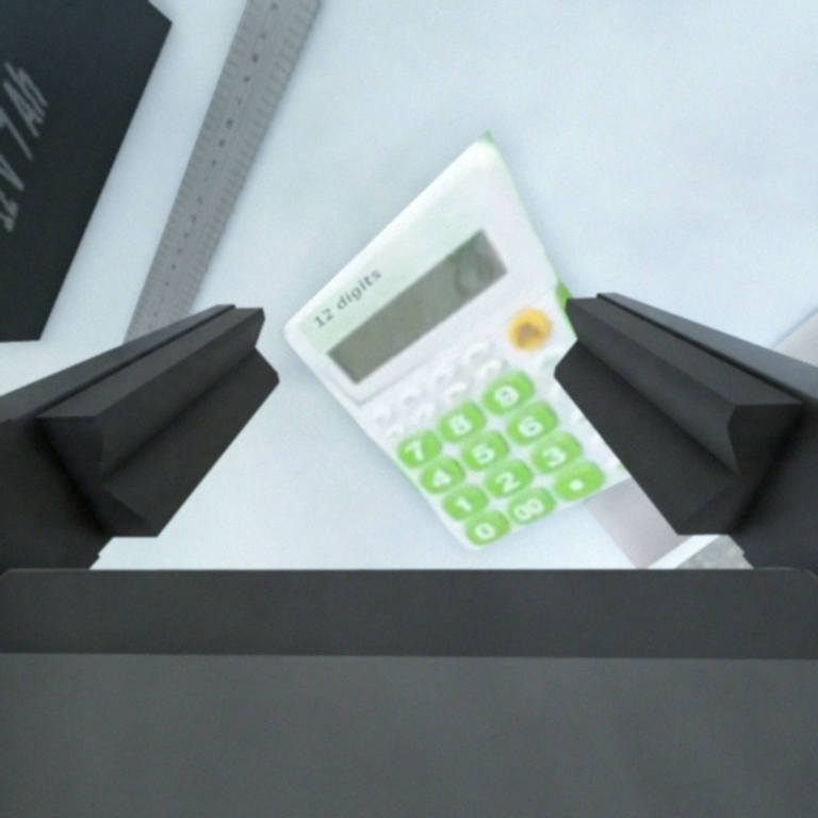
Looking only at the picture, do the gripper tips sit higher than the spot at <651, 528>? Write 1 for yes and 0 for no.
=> 1
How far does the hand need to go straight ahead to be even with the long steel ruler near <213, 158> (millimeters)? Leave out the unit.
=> 117
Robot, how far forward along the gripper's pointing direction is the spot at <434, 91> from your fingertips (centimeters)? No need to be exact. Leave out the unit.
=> 10
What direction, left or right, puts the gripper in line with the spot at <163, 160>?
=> left
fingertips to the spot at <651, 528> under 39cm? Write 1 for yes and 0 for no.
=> 1
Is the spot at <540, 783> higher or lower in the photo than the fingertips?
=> lower
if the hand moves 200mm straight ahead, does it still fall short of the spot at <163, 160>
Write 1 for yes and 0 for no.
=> 0
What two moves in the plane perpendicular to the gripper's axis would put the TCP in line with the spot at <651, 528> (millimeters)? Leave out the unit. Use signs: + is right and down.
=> (117, 107)
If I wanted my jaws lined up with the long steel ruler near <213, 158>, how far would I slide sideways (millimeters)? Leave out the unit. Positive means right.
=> -104
